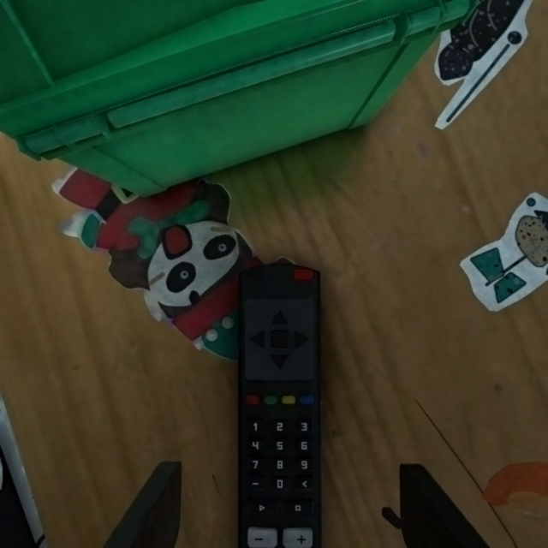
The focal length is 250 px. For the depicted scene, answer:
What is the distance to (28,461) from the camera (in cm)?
12.3

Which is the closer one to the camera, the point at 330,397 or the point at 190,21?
the point at 190,21

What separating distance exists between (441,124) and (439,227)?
0.181ft

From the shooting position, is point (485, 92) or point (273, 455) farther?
point (485, 92)

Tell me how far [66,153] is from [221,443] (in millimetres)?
134

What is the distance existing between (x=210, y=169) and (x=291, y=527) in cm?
16.7

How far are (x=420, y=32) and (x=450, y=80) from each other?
0.083m

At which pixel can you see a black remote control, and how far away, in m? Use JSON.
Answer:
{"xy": [290, 312], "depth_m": 0.108}

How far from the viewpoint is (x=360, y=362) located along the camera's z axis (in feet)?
0.409

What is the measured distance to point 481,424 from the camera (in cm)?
12.3

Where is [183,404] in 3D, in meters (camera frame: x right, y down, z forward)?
(-0.045, 0.065, 0.124)

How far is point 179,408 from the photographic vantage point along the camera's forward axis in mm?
124

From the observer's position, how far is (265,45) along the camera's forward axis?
0.065m

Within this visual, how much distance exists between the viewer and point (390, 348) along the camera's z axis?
0.125 metres

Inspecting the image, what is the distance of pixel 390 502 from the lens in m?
0.121

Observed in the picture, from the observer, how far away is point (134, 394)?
0.124m

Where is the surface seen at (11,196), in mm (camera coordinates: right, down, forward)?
(-138, -41, 131)
